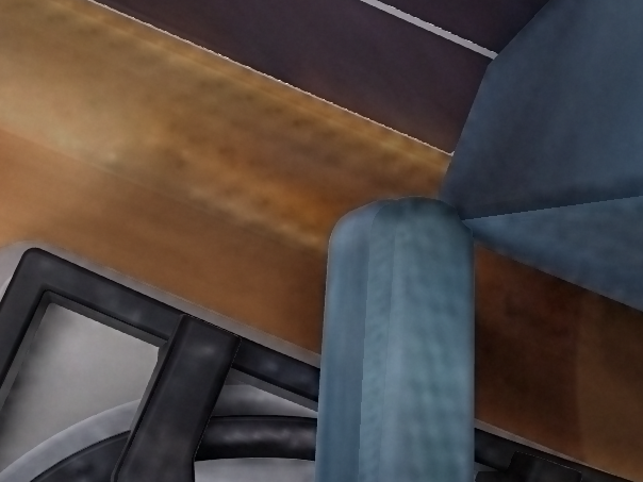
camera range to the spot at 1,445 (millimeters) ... 186
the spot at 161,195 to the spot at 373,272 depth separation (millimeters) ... 67
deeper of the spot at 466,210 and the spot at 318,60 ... spot at 318,60
